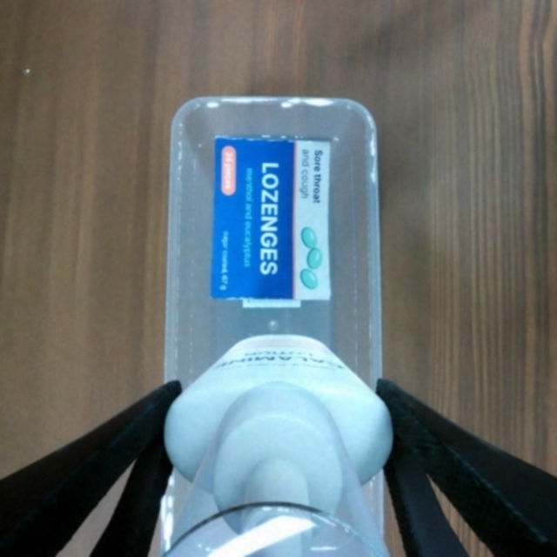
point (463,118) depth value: 29.4 cm.
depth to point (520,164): 29.2 cm.
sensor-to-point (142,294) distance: 27.8 cm.
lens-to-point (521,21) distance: 30.1 cm.
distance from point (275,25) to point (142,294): 30.3 cm.
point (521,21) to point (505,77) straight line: 6.4 cm.
